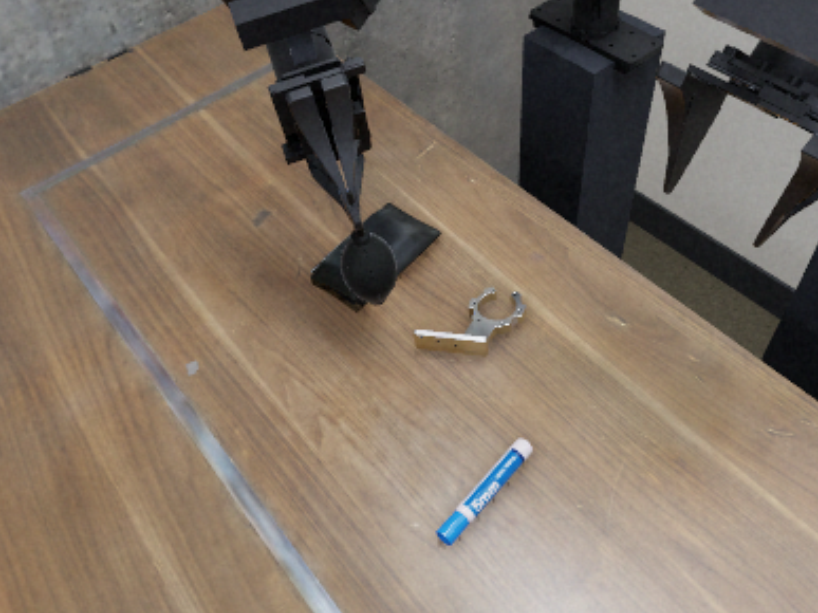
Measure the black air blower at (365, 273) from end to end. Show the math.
Physical size: about 5.8 cm
Edges: (355, 294), (383, 238)
Size in pixels = sqrt((383 - 355)^2 + (294 - 238)^2) = 63 px
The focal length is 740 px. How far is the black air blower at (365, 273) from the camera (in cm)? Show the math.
Distance = focal length * physical size / size in pixels = 740 * 5.8 / 63 = 68.1 cm
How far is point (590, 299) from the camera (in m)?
0.779
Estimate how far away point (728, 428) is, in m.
0.673
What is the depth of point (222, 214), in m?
0.931
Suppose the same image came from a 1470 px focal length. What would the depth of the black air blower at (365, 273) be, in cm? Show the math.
Distance = focal length * physical size / size in pixels = 1470 * 5.8 / 63 = 135.3 cm
